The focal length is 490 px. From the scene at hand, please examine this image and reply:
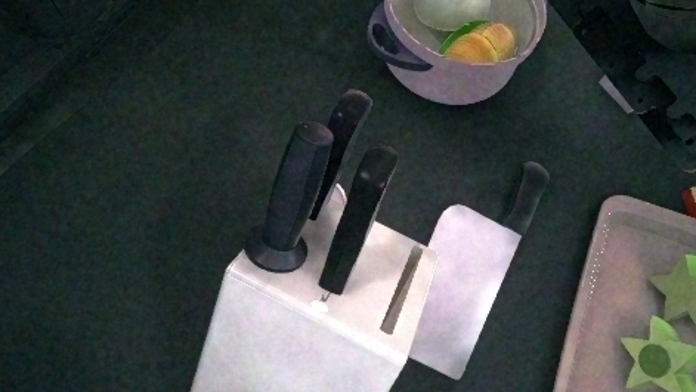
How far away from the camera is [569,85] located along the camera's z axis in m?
0.39

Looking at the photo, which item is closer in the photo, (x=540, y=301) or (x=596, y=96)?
(x=540, y=301)

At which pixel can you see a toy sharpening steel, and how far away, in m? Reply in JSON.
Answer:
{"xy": [299, 198], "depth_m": 0.161}

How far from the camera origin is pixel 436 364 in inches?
11.56

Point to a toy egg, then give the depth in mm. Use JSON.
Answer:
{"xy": [432, 5], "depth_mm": 365}

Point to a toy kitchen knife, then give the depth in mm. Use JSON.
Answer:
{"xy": [353, 225], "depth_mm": 159}

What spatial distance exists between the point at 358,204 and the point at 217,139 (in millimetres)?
215

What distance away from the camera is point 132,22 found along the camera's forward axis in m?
0.38

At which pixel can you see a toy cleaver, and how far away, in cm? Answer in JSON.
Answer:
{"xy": [467, 240], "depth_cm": 32.4}

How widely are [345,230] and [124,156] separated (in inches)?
9.01

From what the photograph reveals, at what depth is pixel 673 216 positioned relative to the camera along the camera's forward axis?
336 mm

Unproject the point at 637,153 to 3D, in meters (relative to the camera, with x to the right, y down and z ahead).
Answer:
(0.223, -0.033, 0.370)

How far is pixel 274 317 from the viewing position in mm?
174

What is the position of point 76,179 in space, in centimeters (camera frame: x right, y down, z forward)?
(-17.4, -1.1, 32.3)

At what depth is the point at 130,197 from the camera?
0.32 meters

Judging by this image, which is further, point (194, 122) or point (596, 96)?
point (596, 96)

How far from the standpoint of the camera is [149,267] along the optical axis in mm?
305

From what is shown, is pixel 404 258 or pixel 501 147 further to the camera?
pixel 501 147

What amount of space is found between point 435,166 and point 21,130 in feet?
0.92

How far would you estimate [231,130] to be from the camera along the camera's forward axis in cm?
34.7

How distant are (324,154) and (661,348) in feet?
0.81
